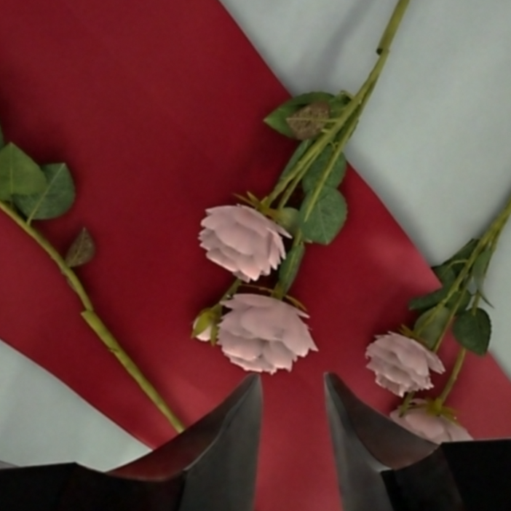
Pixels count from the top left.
### Is the target, the pink flower near <247, 232>, left or right of where the fingers are?
left

### How far apart sideways are the gripper tips and the spot at <501, 174>, and in what direction? No need to be exact.
right: 0.16m

### Approach-axis distance from fingertips to the pink flower near <247, 232>, please. No need to be exact.
0.07m

### What's the forward offset of the spot at <501, 174> from the fingertips along the tool axis? No need to be exact.
0.14m

